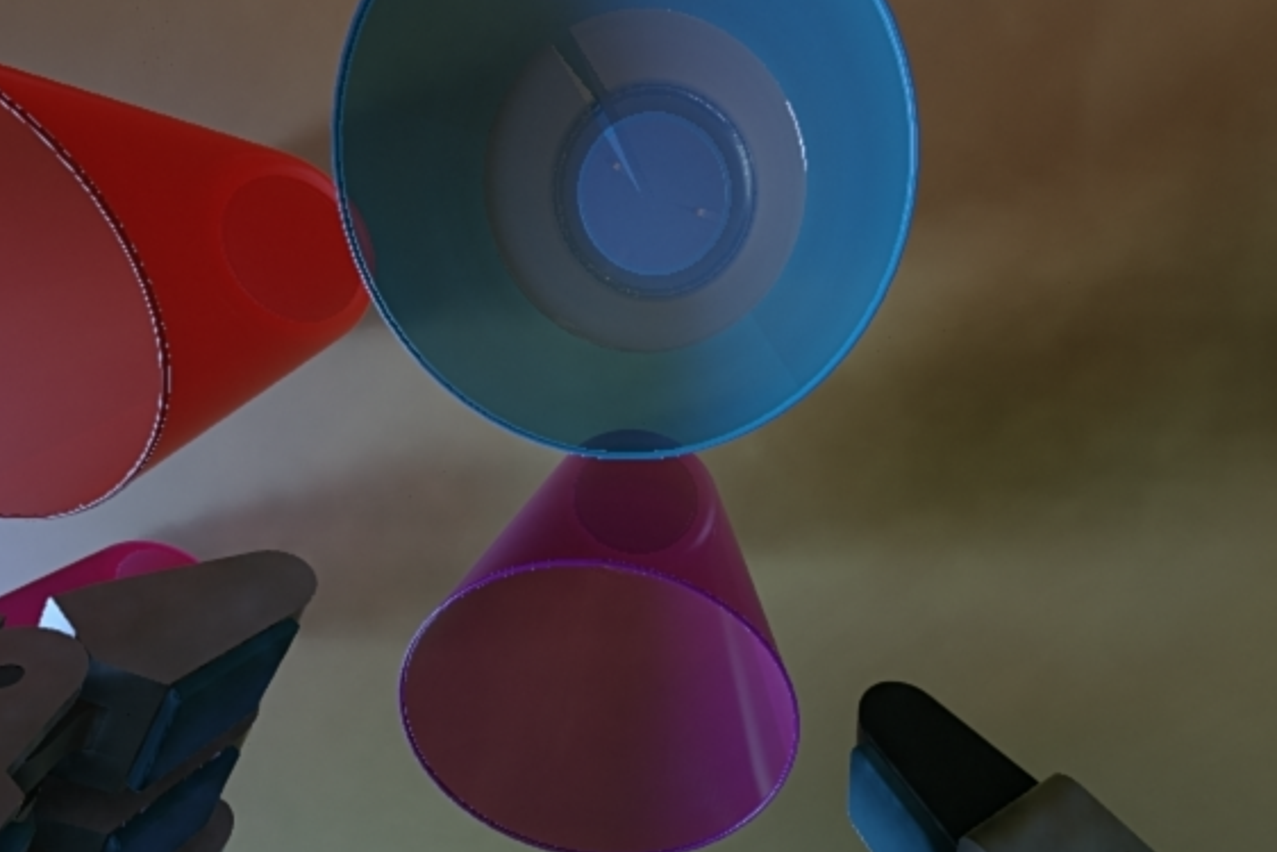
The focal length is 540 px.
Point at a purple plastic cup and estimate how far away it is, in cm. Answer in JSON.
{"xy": [619, 625], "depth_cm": 17.2}
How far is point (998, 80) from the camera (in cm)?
13.8
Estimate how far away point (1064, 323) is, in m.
0.157
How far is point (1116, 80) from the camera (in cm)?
13.7
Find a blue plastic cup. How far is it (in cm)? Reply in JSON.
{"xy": [728, 166], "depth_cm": 11.0}
